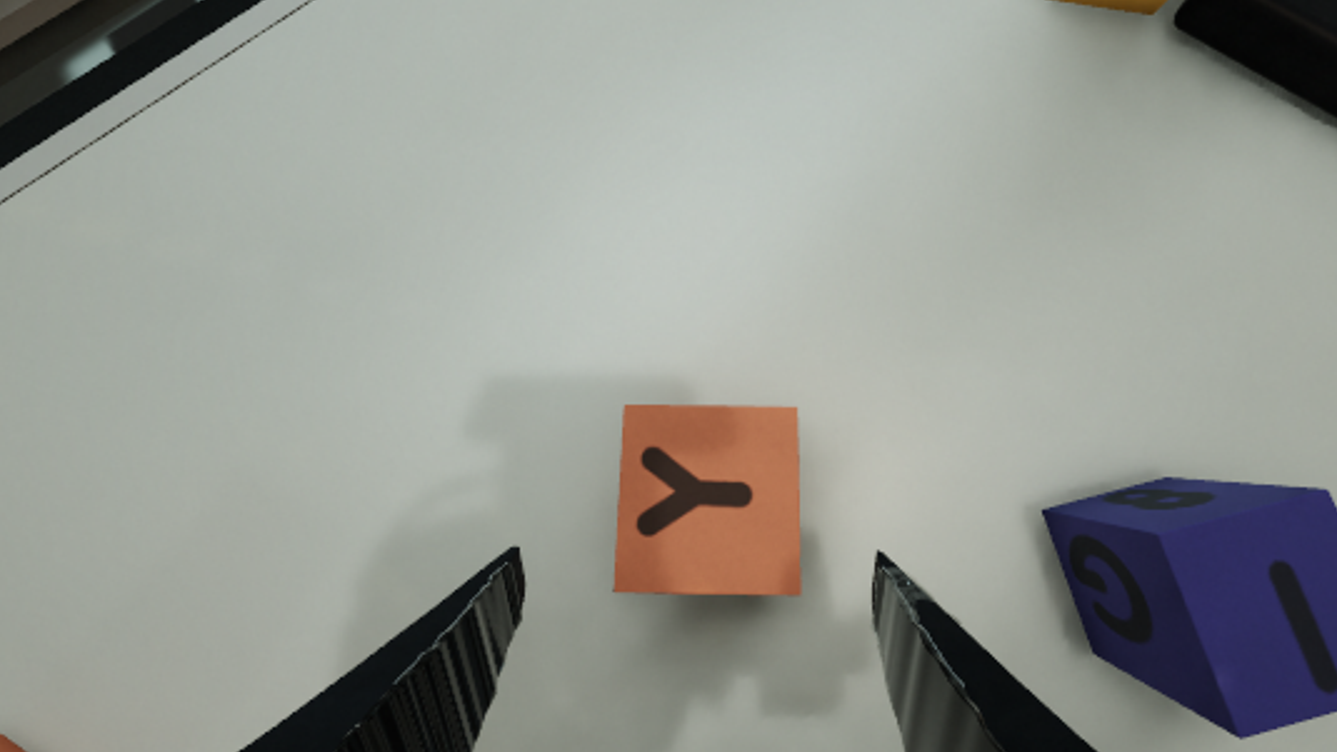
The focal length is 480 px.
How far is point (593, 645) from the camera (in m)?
0.168
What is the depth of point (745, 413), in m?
0.134
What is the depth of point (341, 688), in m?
0.064
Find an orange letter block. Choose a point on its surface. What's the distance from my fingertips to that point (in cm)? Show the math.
Where the fingertips would meet: pixel (695, 577), depth ≈ 9.9 cm
Orange letter block: pixel (683, 470), depth ≈ 13.1 cm
Ahead = object depth - fingertip depth = 13.1 - 9.9 = 3.2 cm
Right of the fingertips ≈ -0.5 cm
Down from the fingertips ≈ -1.4 cm
Distance = sqrt(ahead^2 + right^2 + down^2) = sqrt(3.2^2 + (-0.5)^2 + (-1.4)^2) = 3.5 cm
